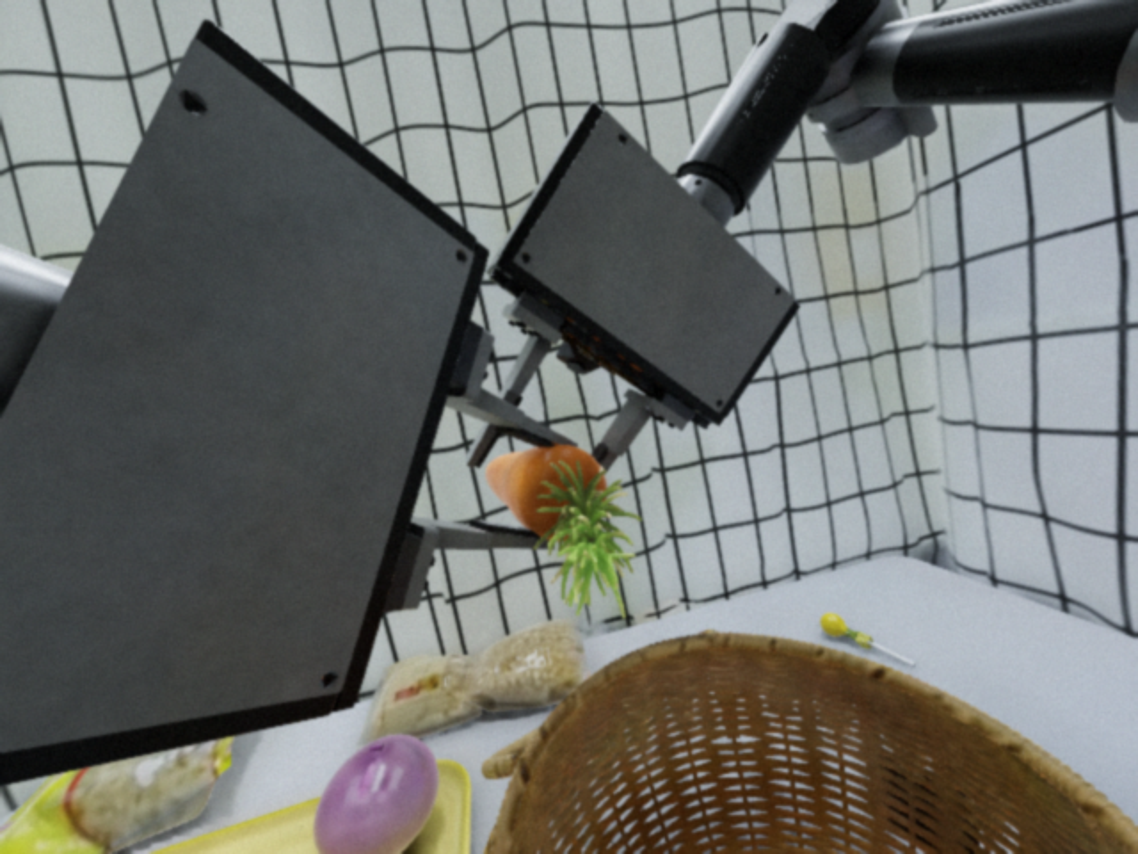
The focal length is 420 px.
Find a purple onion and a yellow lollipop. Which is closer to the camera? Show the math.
Purple onion: pixel (397, 767), depth ≈ 29.4 cm
Yellow lollipop: pixel (831, 625), depth ≈ 42.9 cm
Depths: 29.4 < 42.9
Answer: purple onion
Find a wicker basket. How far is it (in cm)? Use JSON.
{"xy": [916, 806], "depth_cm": 22.0}
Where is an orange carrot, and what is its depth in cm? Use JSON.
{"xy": [562, 477], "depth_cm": 18.3}
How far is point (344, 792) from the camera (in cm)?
28.1
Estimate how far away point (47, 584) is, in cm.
7.7
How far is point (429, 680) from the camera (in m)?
0.427
